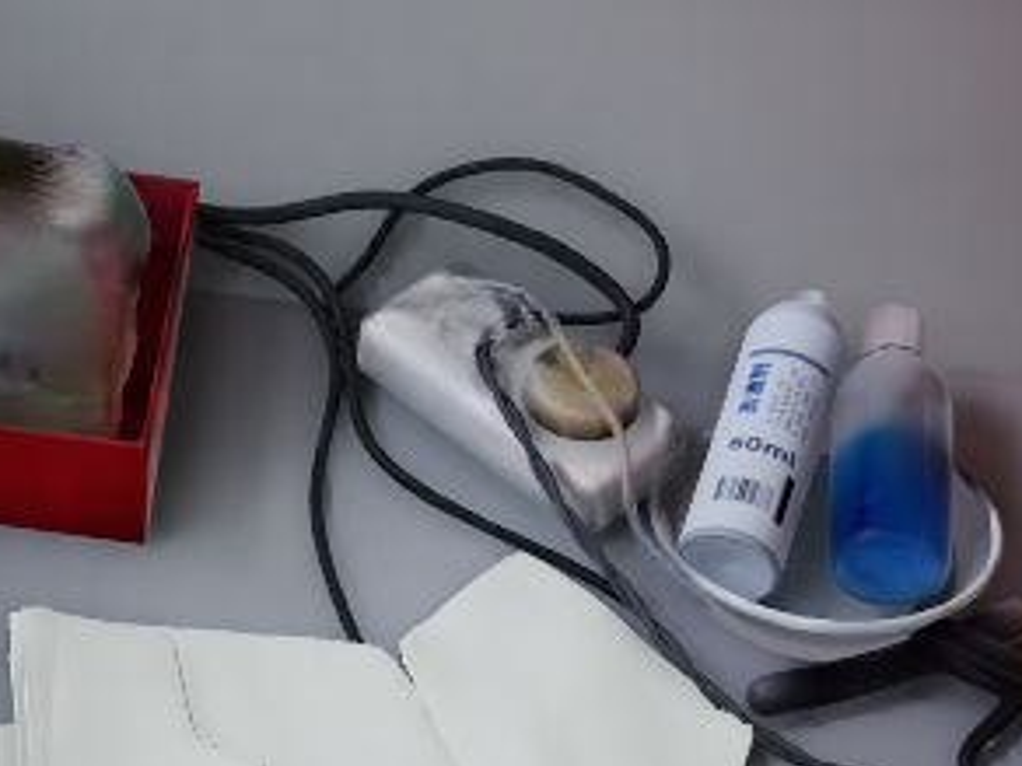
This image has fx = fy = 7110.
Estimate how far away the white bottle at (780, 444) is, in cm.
264.1
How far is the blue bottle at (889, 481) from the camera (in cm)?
272.8
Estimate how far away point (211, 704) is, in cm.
251.1
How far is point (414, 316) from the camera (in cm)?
261.8
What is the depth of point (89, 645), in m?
2.520
